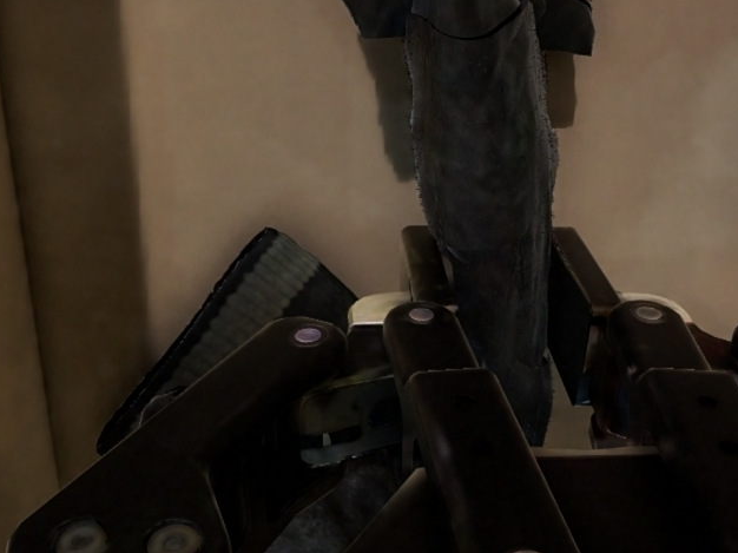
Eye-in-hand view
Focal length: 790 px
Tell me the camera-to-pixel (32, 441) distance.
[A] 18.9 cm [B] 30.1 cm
[A]
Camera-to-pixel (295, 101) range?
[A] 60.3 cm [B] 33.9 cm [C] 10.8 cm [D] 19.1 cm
[D]
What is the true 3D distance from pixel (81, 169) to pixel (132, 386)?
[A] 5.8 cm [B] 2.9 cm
[A]
